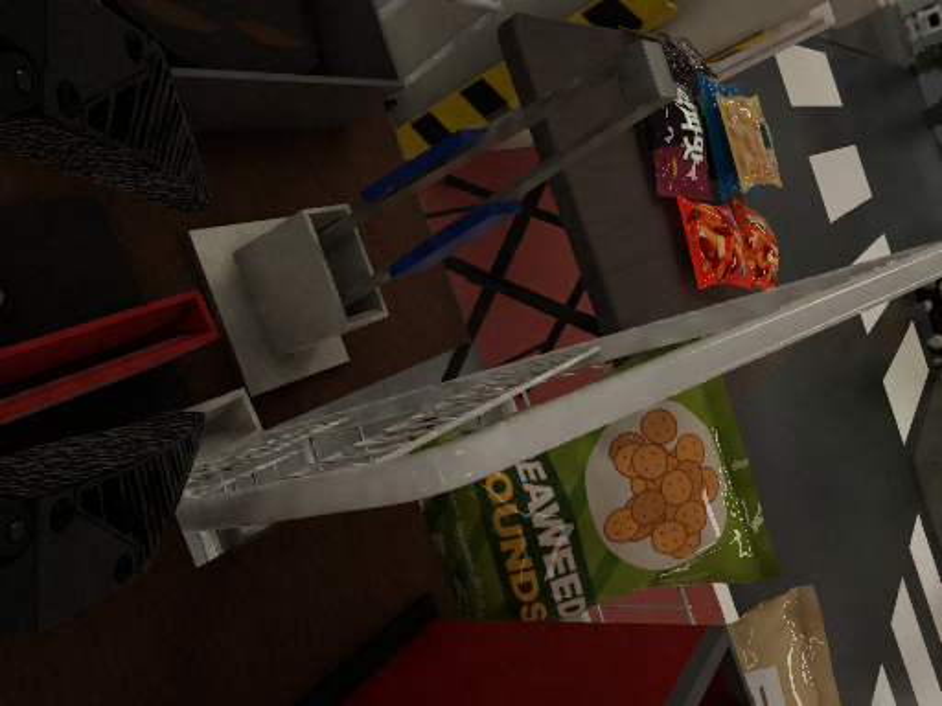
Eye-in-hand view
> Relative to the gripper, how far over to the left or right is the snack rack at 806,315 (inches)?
For the snack rack at 806,315: 8.5 in to the right.
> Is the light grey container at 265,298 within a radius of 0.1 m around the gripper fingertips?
No.
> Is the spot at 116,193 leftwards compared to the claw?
Yes.
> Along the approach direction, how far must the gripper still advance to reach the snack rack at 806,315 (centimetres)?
Roughly 13.8 cm ahead of the tips.
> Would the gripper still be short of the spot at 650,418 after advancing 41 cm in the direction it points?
No.
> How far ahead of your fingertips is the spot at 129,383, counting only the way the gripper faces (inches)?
Looks like 4.4 in.
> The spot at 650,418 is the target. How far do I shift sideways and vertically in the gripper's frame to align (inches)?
The in-plane displacement from the gripper axis to the spot at 650,418 amounts to 6.6 in to the right and 2.5 in down.
